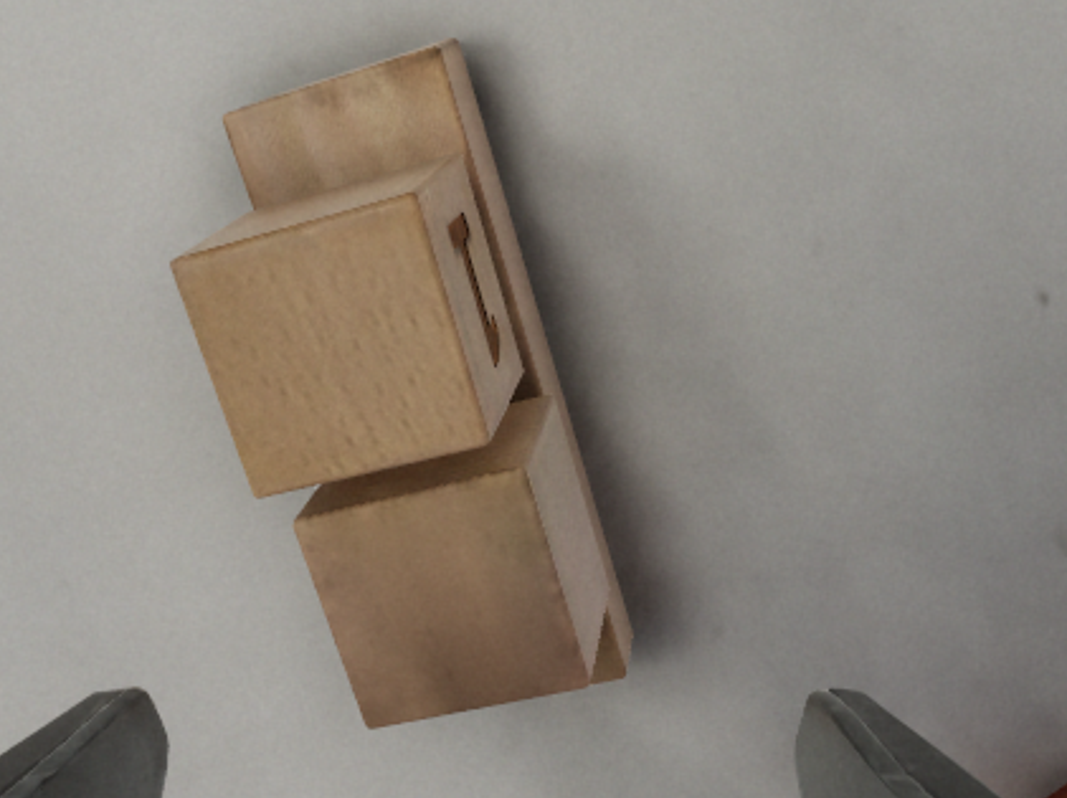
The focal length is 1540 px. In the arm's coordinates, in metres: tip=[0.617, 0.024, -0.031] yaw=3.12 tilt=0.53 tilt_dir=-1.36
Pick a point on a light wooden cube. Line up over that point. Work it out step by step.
Light wooden cube: pixel (351, 328)
Where the gripper would land: (522, 523)
Error right in the image ≈ -0.020 m
Error up in the image ≈ 0.024 m
Image right, in the arm's axes = (cos(yaw), sin(yaw)) = (cos(3.12), sin(3.12)) = (-1.000, 0.022)
Image up, in the arm's axes = (-sin(yaw), cos(yaw)) = (-0.022, -1.000)
Move = error right * image right + error up * image up = -0.020 * (-1.000, 0.022) + 0.024 * (-0.022, -1.000) = (0.019, -0.024) m
Target = tip + move = (0.617, 0.024) + (0.019, -0.024) = (0.636, 0.000) m
Distance to move = sqrt(0.019^2 + (-0.024)^2) = 0.031 m
Lined up to begin with (within 0.02 m)? 0.031 >= 0.02, so no
